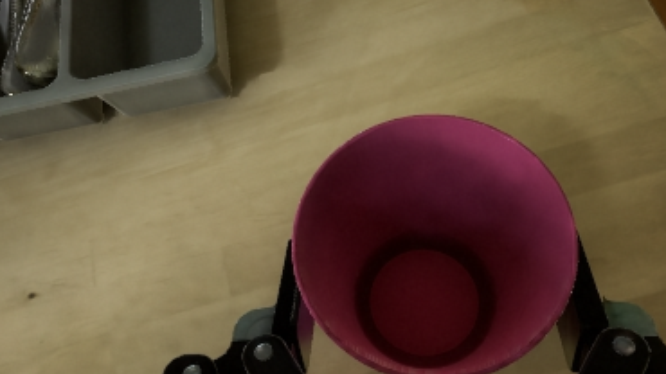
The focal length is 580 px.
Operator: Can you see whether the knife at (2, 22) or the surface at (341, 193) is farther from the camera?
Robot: the knife at (2, 22)
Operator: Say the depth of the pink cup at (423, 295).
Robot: 23.2 cm
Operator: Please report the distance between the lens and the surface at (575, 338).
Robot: 15.0 cm
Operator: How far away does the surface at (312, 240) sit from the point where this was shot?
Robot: 17.6 cm
